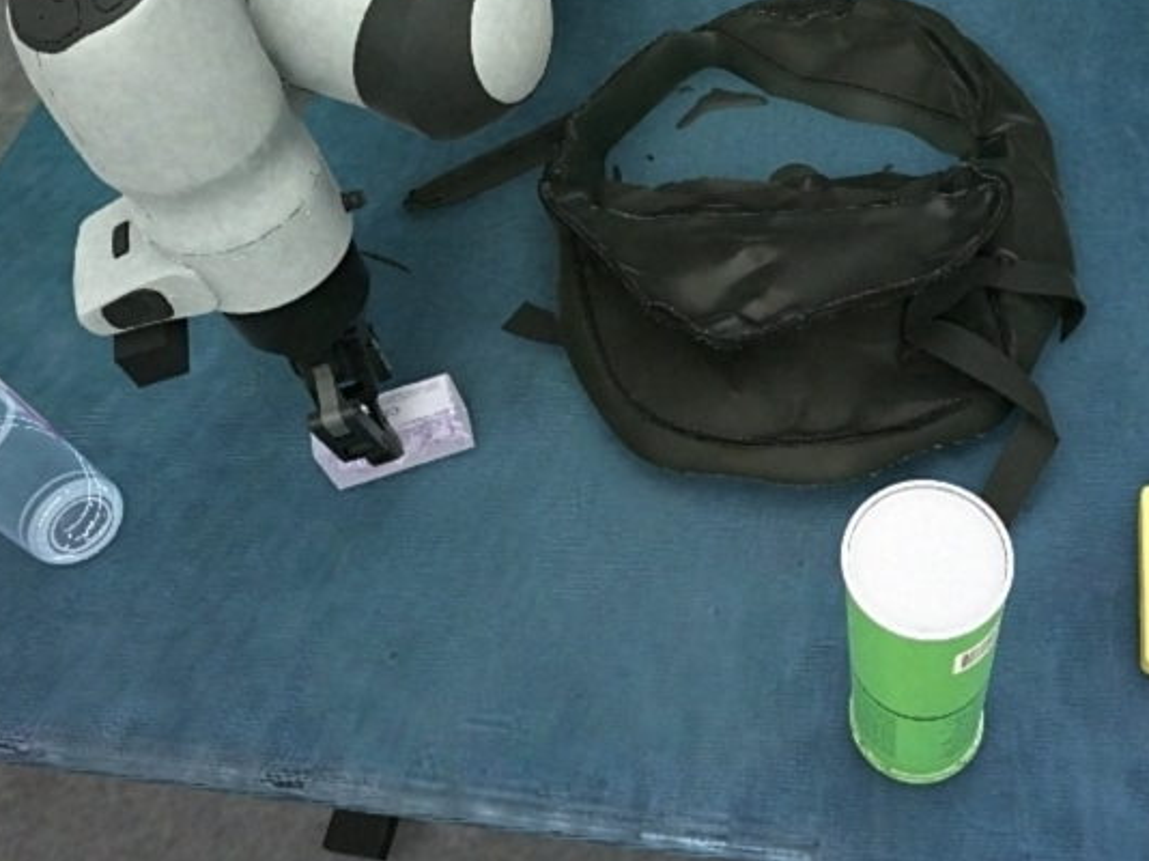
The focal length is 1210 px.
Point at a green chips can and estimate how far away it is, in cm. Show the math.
Location: (909, 715)
Edge pixels: (848, 627), (998, 627)
Span in pixels = 998 - 848 = 150 px
Physical span ≈ 6.4 cm
Distance = focal length * physical span / span in pixels = 1210 * 6.4 / 150 = 51.6 cm
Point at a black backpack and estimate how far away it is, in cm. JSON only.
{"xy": [818, 386], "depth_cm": 74.1}
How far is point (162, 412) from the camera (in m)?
0.812
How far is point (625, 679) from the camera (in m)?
0.674
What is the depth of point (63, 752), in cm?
67.9
